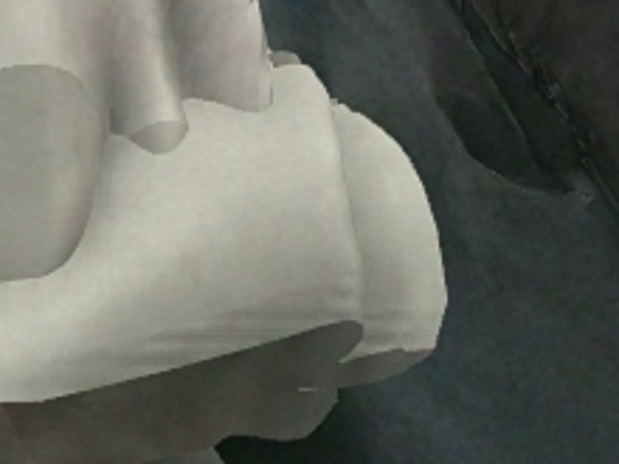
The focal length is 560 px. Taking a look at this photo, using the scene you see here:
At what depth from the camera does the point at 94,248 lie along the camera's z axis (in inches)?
2.65

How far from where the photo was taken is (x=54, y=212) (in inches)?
2.50

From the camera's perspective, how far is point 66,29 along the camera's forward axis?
6.5 centimetres

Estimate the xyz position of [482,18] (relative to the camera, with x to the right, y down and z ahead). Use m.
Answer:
(0.038, -0.049, 0.159)

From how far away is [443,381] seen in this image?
0.131 m

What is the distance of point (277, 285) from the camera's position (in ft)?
0.197

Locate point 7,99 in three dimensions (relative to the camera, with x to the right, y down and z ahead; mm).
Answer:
(-35, -15, 60)

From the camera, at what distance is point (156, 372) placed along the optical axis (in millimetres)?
59

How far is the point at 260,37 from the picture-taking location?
8.4 centimetres

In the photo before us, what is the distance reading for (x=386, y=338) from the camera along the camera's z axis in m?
0.068

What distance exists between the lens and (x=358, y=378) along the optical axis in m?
0.072

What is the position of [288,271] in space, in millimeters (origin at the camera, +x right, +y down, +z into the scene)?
(-3, 5, 61)
